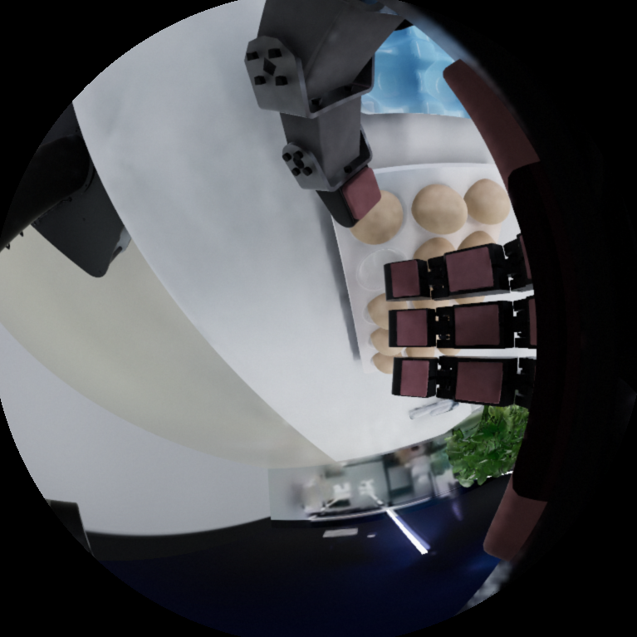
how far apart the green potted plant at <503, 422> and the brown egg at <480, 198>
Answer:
Approx. 56.9 centimeters
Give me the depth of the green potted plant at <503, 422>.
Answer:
Approx. 39.8 centimeters
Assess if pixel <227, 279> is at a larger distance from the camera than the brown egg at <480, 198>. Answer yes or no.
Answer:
Yes
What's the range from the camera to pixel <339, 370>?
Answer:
Approx. 38.4 centimeters
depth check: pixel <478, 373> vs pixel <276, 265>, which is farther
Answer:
Pixel <276, 265>
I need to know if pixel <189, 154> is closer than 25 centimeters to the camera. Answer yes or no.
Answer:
Yes
